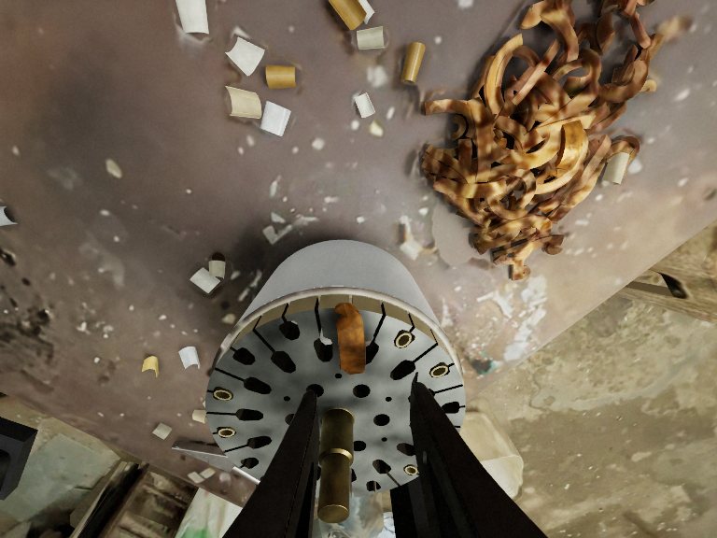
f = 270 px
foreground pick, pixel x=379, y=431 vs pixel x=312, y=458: Pixel x=312, y=458.
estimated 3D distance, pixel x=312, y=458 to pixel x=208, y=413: 8 centimeters.
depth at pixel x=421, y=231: 20 centimeters.
